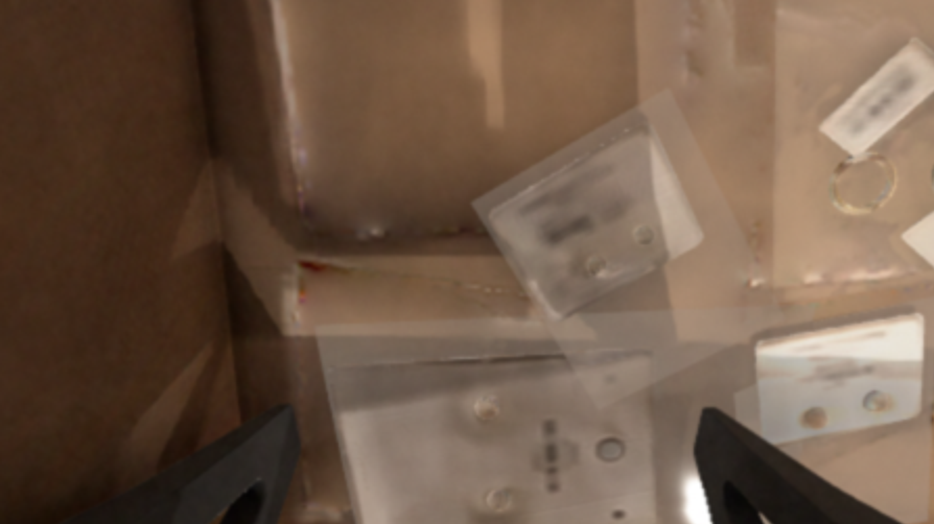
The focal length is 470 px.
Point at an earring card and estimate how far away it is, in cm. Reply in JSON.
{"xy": [446, 449], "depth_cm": 11.8}
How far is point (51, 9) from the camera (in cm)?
6.4
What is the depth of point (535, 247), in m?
0.10
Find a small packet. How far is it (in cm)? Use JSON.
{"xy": [598, 259], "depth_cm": 10.3}
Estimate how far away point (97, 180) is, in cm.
7.2
